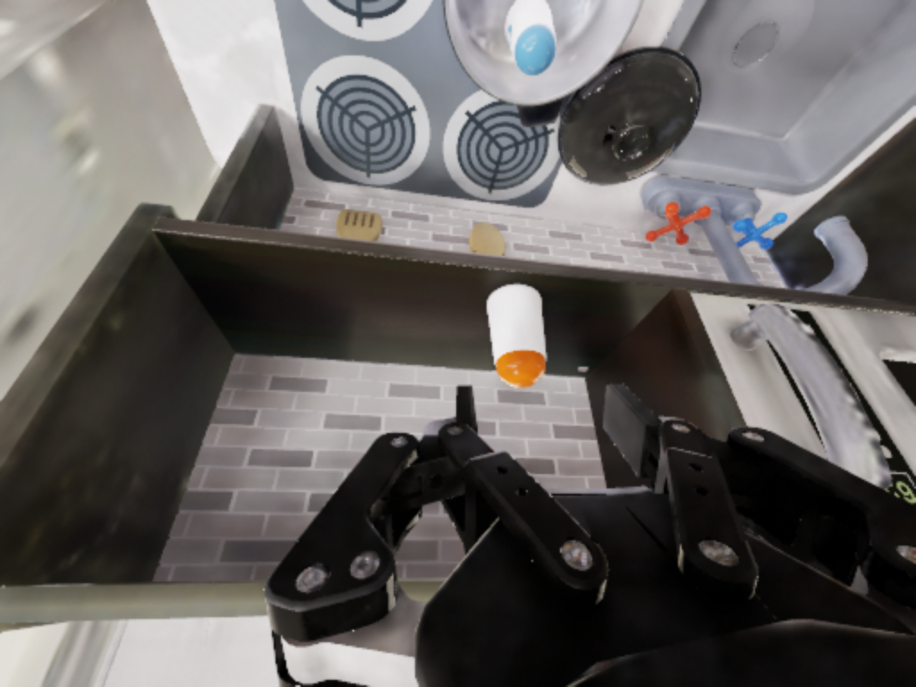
The real-world width of the white shaker at (514, 305) is close to 29 mm.
Given the red faucet handle at (675, 222) and the dark pot lid at (643, 118), the farther one from the lens is the red faucet handle.
The white shaker at (514, 305) has a depth from the camera of 214 mm.
Ranking the faucet at (850, 269) and the blue faucet handle at (764, 242) by depth, the farther comes out as the blue faucet handle.
The straight-line distance between the red faucet handle at (675, 222) and the dark pot lid at (643, 118) is 106 mm.
